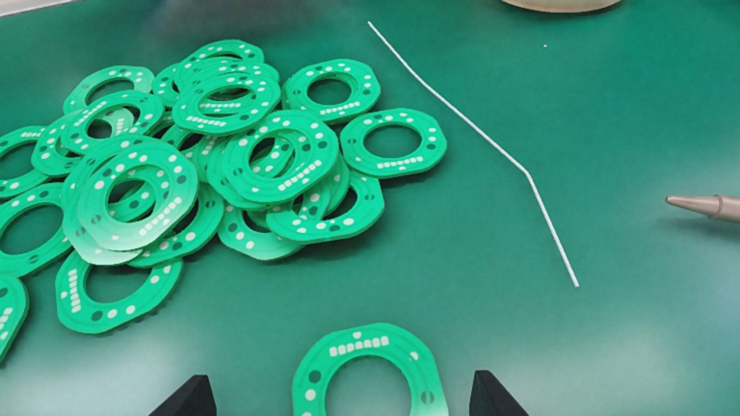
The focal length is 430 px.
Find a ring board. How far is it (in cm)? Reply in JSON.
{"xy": [103, 232], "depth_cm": 14.3}
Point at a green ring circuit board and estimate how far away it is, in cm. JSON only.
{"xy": [381, 338], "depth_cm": 12.3}
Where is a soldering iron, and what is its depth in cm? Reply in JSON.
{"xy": [727, 213], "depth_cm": 12.7}
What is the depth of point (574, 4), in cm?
21.1
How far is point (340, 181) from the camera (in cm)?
15.3
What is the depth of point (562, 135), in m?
0.168
